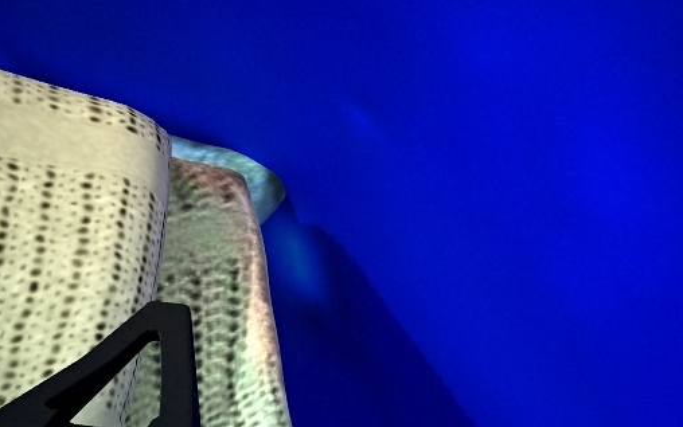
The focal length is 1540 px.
Estimate the distance between the camera and pixel (387, 336). Answer in centimetres.
Answer:
92.7
What's the depth of pixel (502, 400) in this frame, in centimetres?
Answer:
90.0
Pixel (514, 51) and pixel (436, 404): which one is nearer to the camera?
Answer:
pixel (514, 51)
Checking: how far is pixel (387, 336) from pixel (676, 86), in centimetres?
Answer:
31.0
Is it pixel (167, 128) or pixel (616, 70) that's farther from the camera?
Answer:
pixel (167, 128)
